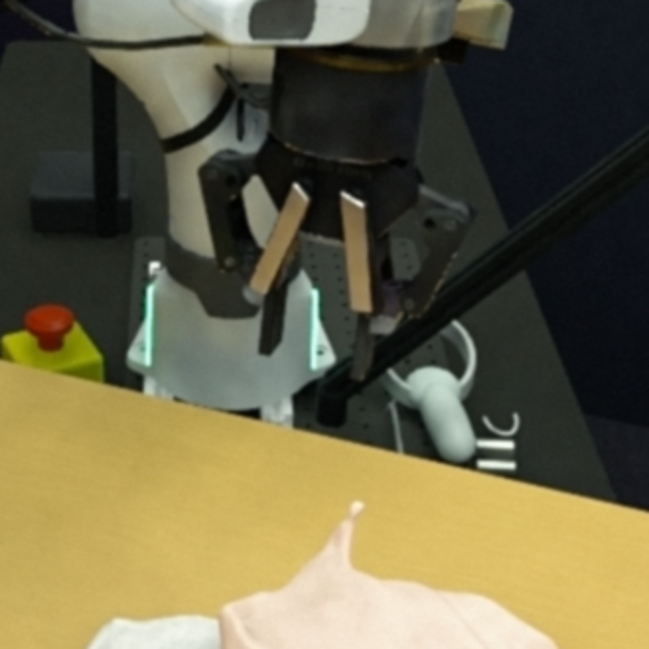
<question>Taking depth into account, what's the distance between the controller at (440, 423) and the surface at (371, 636)?</question>
<answer>0.47 meters</answer>
<question>From the camera's point of view, is the controller at (440, 423) more than 3 meters away? True or false?</question>
<answer>False</answer>
<question>Compute the depth of the surface at (371, 636) in camera coordinates.</question>
<answer>0.75 meters</answer>
<question>the surface at (385, 354) vs the surface at (567, 44), which is further away</question>
<answer>The surface at (567, 44)</answer>
<question>How far is the surface at (476, 622) from where the picture was taken?</question>
<answer>0.75 meters</answer>
<question>Is it more than 3 meters from the camera to the surface at (456, 429)? True or false?</question>
<answer>False</answer>
<question>How far is the surface at (239, 407) from where the picture was taken?</question>
<answer>1.20 meters</answer>
